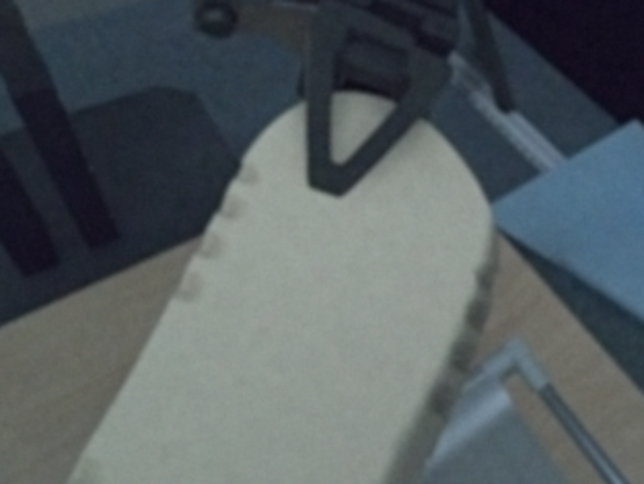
Question: Is the beige clog near (303,375) more remote from the camera than point (542,353)?
A: Yes
B: No
Answer: B

Question: How far into the scene is point (517,77), counting from the camera?
A: 15.8 centimeters
B: 34.6 centimeters
C: 75.8 centimeters
D: 166.2 centimeters
Answer: D

Question: How far apart, point to point, are the beige clog near (303,375) and point (439,50)?
A: 76.9 centimeters
B: 26.9 centimeters
C: 45.5 centimeters
D: 15.9 centimeters
Answer: D

Question: Find the distance between point (439,50) and the camera.
A: 48.1 centimeters
B: 15.4 centimeters
C: 27.2 centimeters
Answer: C

Question: Point (118,91) or point (330,143), which one's closer?
A: point (330,143)
B: point (118,91)
Answer: A

Question: what is distance of point (278,91) to the camera
A: 106.4 centimeters
B: 384.9 centimeters
C: 163.4 centimeters
D: 250.7 centimeters
Answer: C

Question: is the camera less than 200 centimeters away from point (482,149)
A: Yes
B: No
Answer: A

Question: Estimate the distance that separates point (542,353) and point (482,149).
A: 215.2 centimeters
B: 49.4 centimeters
C: 103.1 centimeters
Answer: C

